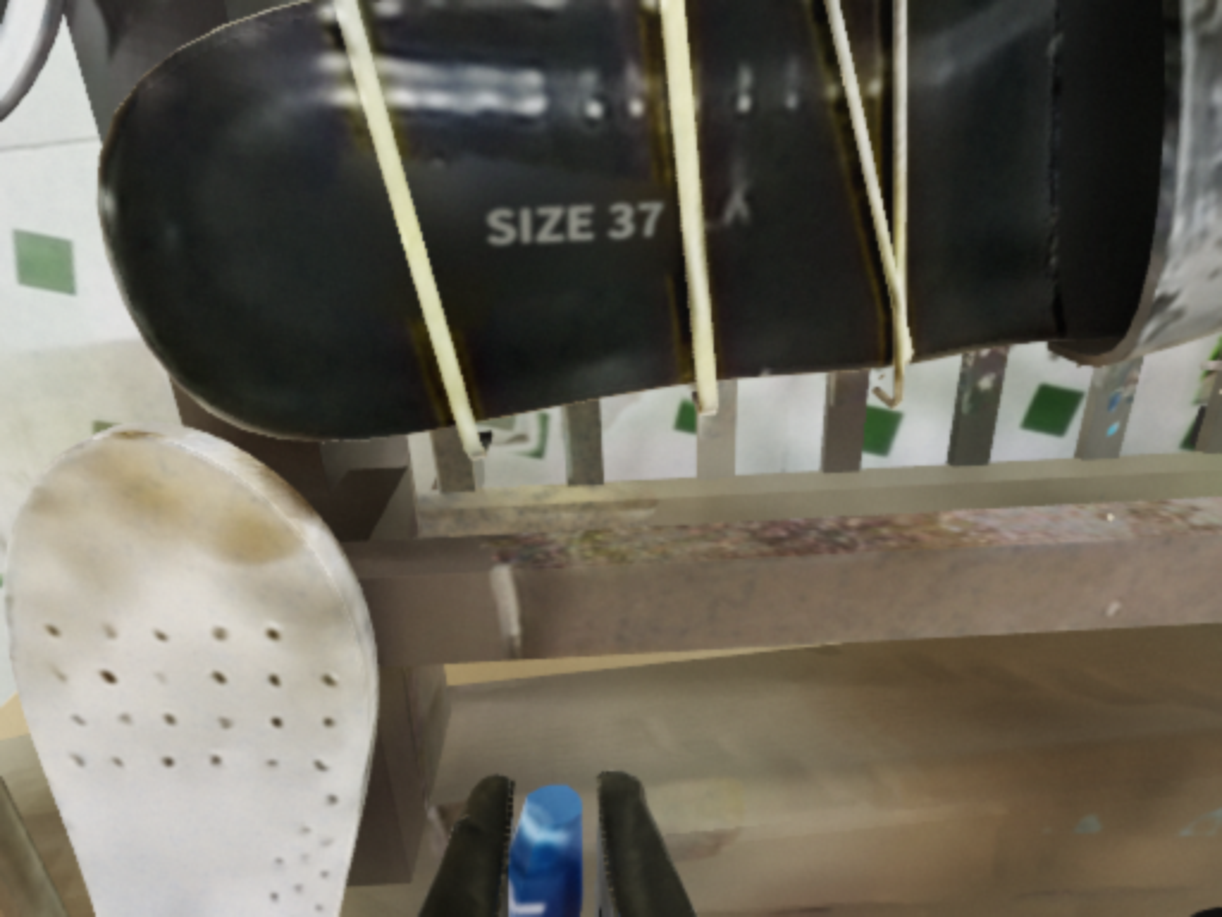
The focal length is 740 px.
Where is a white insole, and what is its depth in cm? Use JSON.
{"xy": [261, 719], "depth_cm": 16.7}
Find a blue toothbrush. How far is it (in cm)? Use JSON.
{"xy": [540, 851], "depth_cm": 7.6}
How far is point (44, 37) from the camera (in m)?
0.118
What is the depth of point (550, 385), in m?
0.104
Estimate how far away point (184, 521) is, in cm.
14.5
